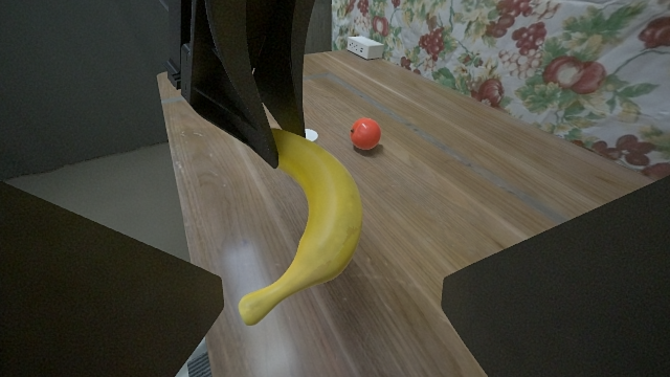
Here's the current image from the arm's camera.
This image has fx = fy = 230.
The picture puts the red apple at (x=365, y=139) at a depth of 41.9 cm.
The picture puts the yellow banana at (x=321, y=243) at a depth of 12.7 cm.
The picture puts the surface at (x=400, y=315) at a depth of 24.5 cm.
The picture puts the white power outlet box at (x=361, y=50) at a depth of 86.2 cm.
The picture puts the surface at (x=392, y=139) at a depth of 48.5 cm.
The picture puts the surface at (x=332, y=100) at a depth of 60.9 cm.
